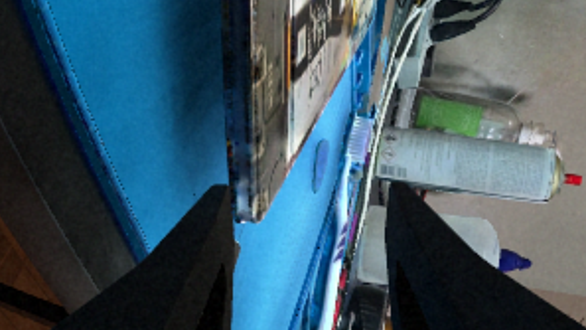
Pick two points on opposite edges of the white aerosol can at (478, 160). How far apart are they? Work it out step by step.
True size ≈ 5.1 cm
Edge pixels: (474, 195), (481, 138)
Size in the image = √((481 - 474)² + (195 - 138)²) = 57 px
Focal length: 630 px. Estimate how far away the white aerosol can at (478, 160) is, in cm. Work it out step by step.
Depth = focal length × true size / size in the image = 630 × 5.1 / 57 = 56.4 cm
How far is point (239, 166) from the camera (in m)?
0.146
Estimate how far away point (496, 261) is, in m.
0.548
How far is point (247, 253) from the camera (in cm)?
23.1
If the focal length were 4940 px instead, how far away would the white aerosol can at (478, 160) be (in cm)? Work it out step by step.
Depth = focal length × true size / size in the image = 4940 × 5.1 / 57 = 442.0 cm
